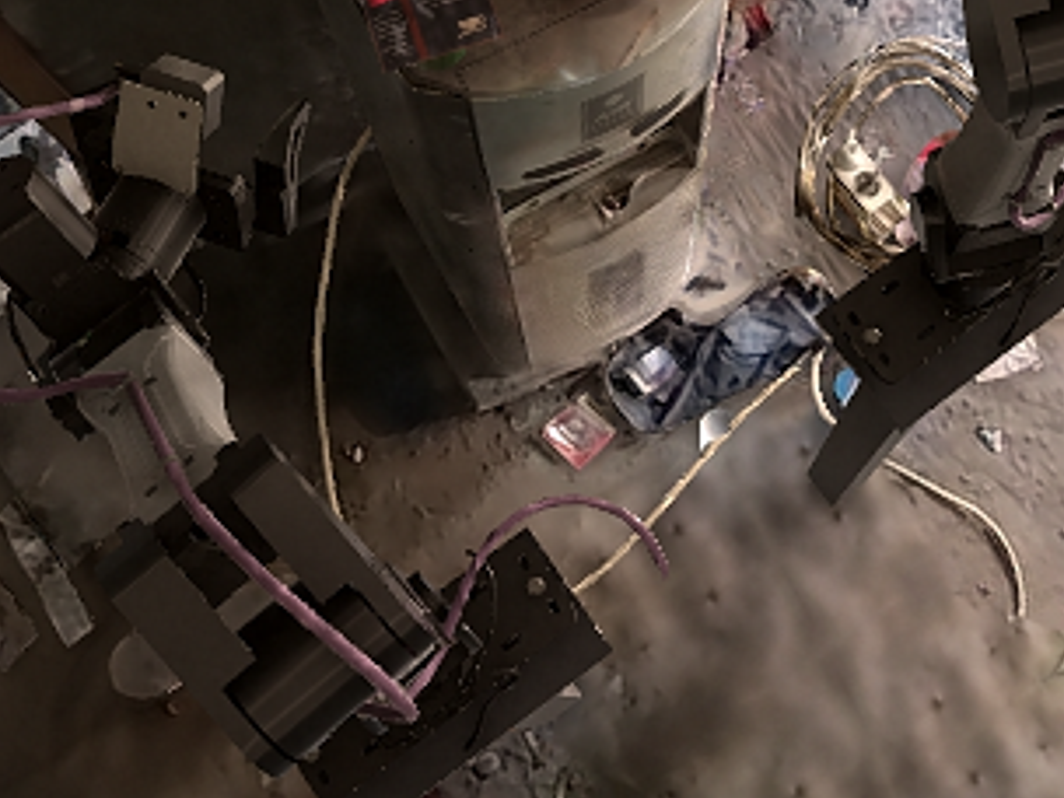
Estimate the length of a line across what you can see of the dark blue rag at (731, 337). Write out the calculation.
Actual span ≈ 33.7 cm
Edge pixels: (609, 398), (832, 289)
Span in the image = √((832 − 609)² + (398 − 289)²) = 248 px
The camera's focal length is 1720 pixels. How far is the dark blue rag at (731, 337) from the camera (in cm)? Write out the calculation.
Depth = focal length × actual span / span in the image = 1720 × 33.7 / 248 = 233.7 cm
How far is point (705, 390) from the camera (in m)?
2.315
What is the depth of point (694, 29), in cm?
138.9
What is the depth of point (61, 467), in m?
2.273
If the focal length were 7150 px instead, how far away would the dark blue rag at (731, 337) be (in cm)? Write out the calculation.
Depth = focal length × actual span / span in the image = 7150 × 33.7 / 248 = 971.6 cm
